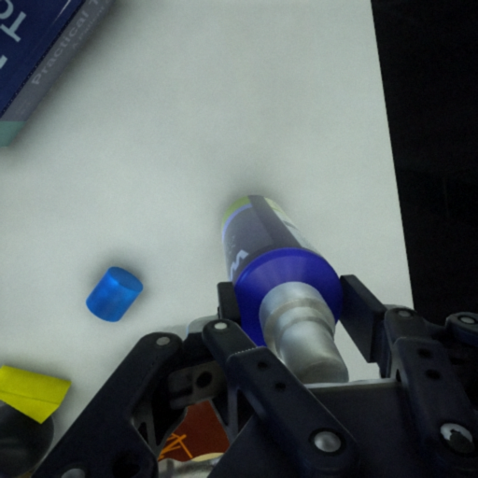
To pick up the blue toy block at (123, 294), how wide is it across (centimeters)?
~3.0 centimeters
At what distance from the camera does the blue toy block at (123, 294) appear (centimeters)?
~28.7 centimeters
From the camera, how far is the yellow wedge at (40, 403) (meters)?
~0.306 meters
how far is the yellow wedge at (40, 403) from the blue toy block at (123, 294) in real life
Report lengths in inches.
~4.6 inches
